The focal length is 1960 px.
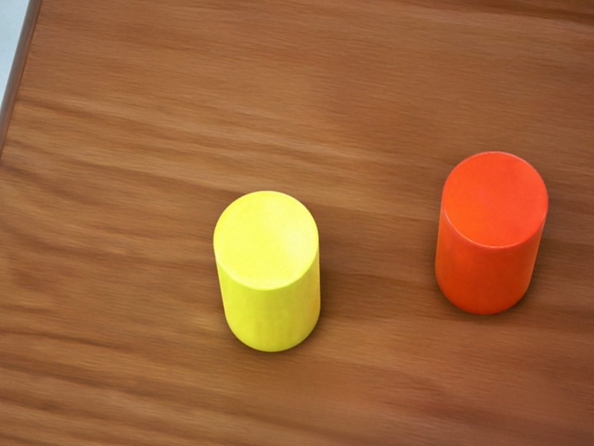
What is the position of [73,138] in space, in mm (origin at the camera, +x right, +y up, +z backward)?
(-72, 27, -628)

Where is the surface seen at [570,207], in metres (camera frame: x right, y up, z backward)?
(0.086, 0.005, -0.615)

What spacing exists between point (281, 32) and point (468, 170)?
0.363 feet

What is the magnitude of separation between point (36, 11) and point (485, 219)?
0.600 ft

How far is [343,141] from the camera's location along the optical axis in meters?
0.625

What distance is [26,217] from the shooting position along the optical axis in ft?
2.032

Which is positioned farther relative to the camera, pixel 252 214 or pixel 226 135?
pixel 226 135

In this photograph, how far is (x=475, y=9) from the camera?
25.18 inches

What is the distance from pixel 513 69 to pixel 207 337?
132 mm

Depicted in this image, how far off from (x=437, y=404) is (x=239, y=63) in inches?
5.12

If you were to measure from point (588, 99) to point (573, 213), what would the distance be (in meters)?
0.039

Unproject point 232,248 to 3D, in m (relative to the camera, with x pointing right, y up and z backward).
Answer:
(-0.018, -0.007, -0.549)

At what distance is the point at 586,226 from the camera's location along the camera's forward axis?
61.3 centimetres

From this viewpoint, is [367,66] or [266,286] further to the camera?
[367,66]

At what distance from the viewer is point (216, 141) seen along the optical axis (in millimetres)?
626

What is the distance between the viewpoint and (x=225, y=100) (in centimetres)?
63.1

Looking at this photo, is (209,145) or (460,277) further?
(209,145)

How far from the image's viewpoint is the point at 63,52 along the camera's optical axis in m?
0.639

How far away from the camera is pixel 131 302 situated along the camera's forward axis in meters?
0.608

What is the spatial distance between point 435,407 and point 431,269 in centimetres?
4.4

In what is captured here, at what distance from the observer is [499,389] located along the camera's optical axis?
1.953ft
